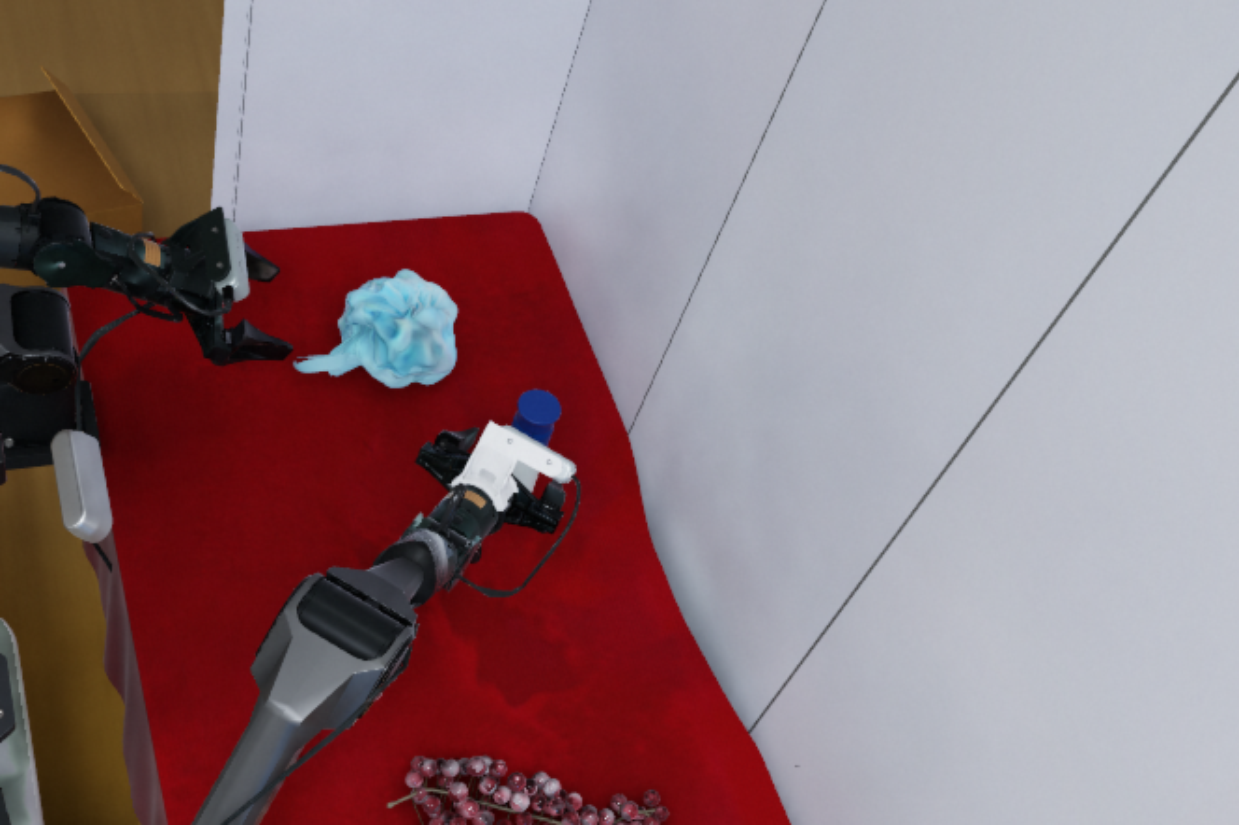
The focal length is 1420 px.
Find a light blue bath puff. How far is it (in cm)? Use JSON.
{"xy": [398, 348], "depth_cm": 164.6}
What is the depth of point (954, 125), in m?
1.160
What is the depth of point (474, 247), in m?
1.911
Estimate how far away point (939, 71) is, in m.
1.168
